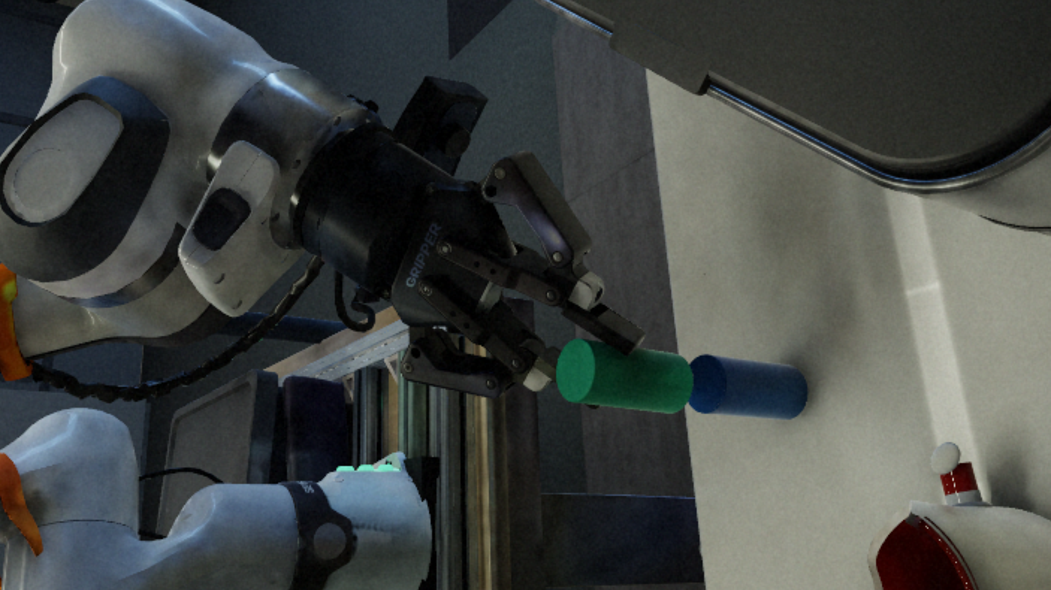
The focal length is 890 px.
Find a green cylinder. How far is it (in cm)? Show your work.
Pixel: (633, 378)
Edges: (556, 368), (693, 384)
Apparent size = sqrt((693 - 556)^2 + (384 - 368)^2) = 138 px
Real size ≈ 6.7 cm
Depth = focal length * real size / apparent size = 890 * 6.7 / 138 = 43.2 cm
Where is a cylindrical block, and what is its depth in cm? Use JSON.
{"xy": [748, 390], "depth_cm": 44.3}
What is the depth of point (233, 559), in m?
0.82
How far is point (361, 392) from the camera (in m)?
1.16
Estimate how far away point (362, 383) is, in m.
1.15
